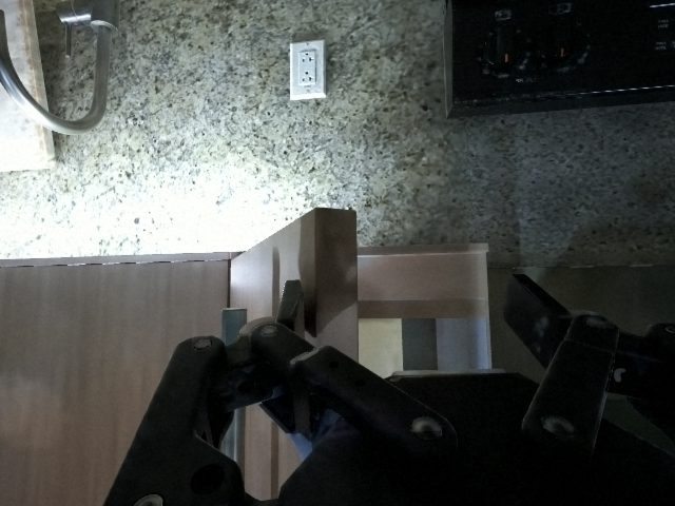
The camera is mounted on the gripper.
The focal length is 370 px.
Please report the distance between the lens and the faucet at (34, 106). Measure in inches. Digits only.
22
how far away is the faucet at (34, 106) from the spot at (157, 110)
Measure in inches. Digits only.
9
Given the spot at (27, 112) and the spot at (157, 110), return the one closer to the camera.
spot at (27, 112)
Please give distance of the spot at (27, 112) from the spot at (370, 129). Measure in inches. Digits only.
22
Give me the range from the camera to the spot at (637, 32). Measure in inches. Digits only.
20
Tell me the distance from the camera to the spot at (190, 58). Measure in inches. Digits only.
29
Am I right that the spot at (485, 84) is closer to the camera than the spot at (370, 129), or not?
Yes
need distance the spot at (190, 58) to the spot at (469, 241)
Measure in inches. Digits only.
26
